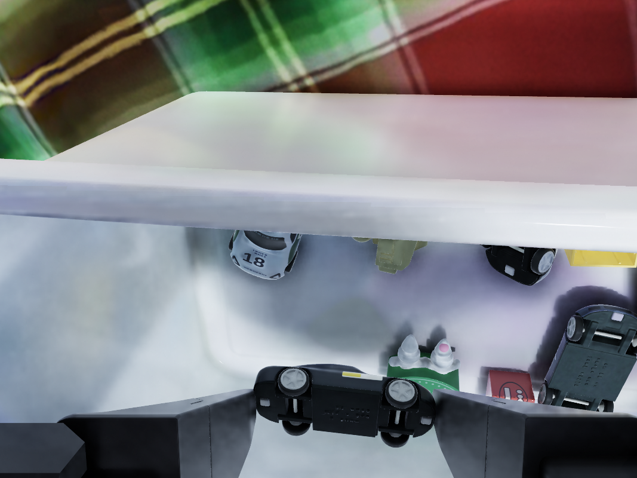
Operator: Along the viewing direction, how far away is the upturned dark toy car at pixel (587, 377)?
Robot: ~23.1 centimetres
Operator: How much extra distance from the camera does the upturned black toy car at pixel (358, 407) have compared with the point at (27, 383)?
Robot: ~2.6 centimetres
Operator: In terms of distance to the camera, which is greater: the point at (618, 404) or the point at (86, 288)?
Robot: The point at (618, 404)
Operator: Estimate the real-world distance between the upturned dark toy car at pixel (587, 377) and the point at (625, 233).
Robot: ~16.6 centimetres
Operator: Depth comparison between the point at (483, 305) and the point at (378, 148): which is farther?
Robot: The point at (483, 305)
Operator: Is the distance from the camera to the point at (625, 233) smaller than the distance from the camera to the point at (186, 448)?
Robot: Yes
